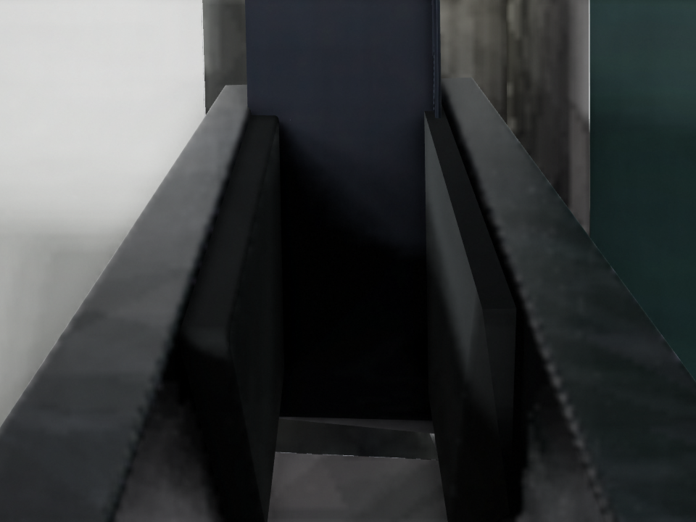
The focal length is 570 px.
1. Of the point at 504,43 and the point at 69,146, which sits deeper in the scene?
The point at 504,43 is further.
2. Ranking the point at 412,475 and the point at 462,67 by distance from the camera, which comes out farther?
The point at 462,67 is more distant.
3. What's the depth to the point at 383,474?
I'd estimate 2.8in.
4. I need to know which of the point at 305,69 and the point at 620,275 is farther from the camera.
The farther one is the point at 620,275.
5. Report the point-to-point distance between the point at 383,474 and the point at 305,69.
Roughly 1.9in in a straight line.
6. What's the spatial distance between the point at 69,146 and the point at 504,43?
I'd say 4.7in.
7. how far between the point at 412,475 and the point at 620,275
Best guess: 4.2in.
